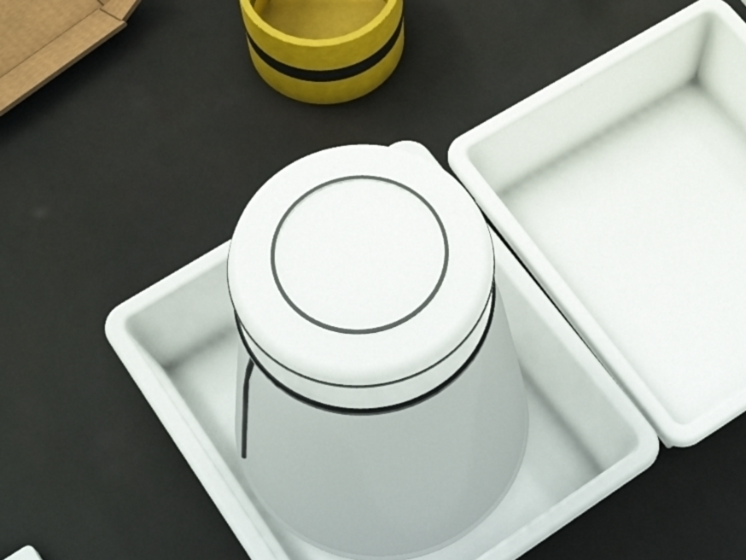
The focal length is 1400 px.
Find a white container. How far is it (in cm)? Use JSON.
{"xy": [313, 247], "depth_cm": 49.8}
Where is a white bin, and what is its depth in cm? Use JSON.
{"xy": [665, 232], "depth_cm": 69.3}
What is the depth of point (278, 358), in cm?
48.6
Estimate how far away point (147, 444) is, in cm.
65.0
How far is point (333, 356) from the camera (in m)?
0.480
